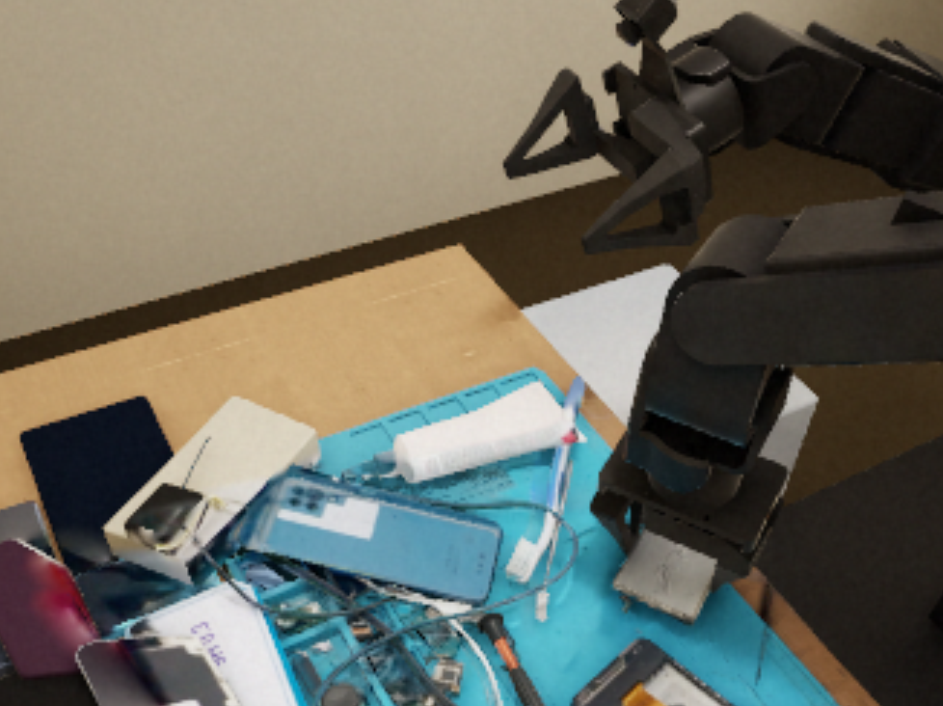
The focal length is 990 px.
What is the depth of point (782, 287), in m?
0.449
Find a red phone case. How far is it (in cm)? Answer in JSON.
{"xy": [50, 638], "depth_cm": 60.3}
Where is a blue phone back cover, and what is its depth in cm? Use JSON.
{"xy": [435, 551], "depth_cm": 67.0}
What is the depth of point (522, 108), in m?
2.131
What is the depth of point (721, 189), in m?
2.381
